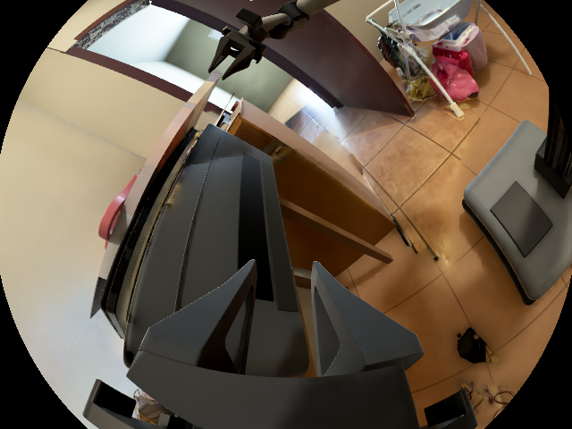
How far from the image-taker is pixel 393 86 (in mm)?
845

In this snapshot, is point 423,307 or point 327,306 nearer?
point 327,306

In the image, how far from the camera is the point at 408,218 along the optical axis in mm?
855

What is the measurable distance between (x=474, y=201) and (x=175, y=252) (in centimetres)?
78.9

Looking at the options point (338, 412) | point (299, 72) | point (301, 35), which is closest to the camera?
point (338, 412)

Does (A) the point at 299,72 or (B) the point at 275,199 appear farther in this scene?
(A) the point at 299,72

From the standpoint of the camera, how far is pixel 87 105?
578 mm

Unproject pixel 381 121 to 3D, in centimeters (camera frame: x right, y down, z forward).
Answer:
(68.3, -67.0, 122.7)

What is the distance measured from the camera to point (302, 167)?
1.992ft

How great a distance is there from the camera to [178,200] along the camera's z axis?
18.6cm

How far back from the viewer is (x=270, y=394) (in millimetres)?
31

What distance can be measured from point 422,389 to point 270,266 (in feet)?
2.89

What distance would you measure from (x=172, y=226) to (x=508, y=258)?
2.601 ft

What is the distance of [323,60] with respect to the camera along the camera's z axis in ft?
3.40

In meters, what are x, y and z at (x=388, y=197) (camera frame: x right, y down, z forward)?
(0.559, -0.095, 1.001)

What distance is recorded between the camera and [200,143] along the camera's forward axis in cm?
28.3

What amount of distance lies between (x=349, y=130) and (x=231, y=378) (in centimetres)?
171.8
